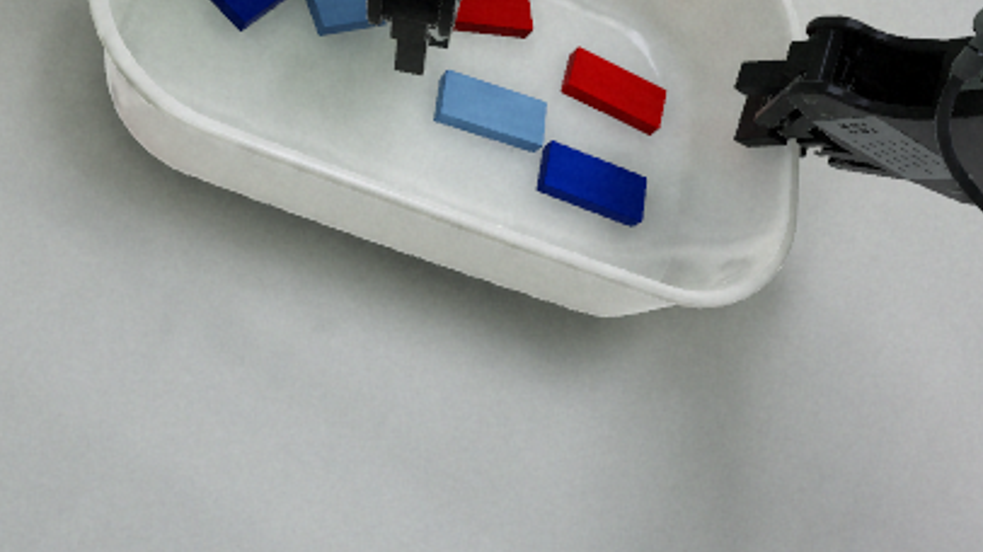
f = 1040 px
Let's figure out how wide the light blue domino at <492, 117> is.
approx. 2.1 centimetres

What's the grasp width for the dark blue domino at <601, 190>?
approx. 2.1 centimetres

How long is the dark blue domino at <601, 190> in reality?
approx. 4.4 centimetres

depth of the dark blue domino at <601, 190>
approx. 39.3 centimetres

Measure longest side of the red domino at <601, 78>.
approx. 4.4 centimetres

